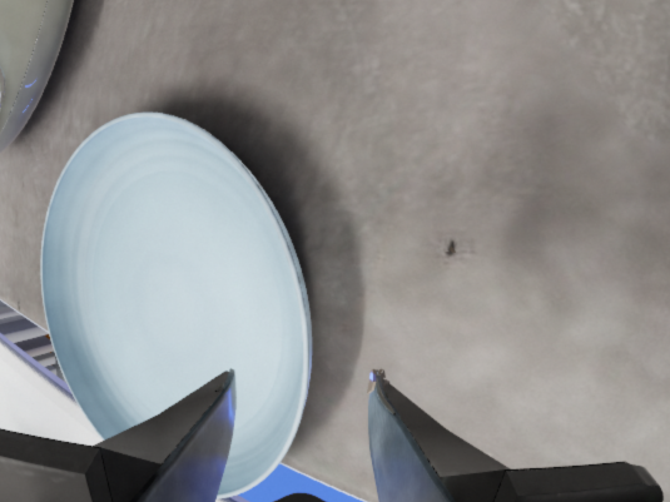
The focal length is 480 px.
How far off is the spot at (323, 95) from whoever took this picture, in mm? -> 193
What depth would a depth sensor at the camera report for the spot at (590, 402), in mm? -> 156
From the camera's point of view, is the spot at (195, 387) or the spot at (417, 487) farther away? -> spot at (195, 387)
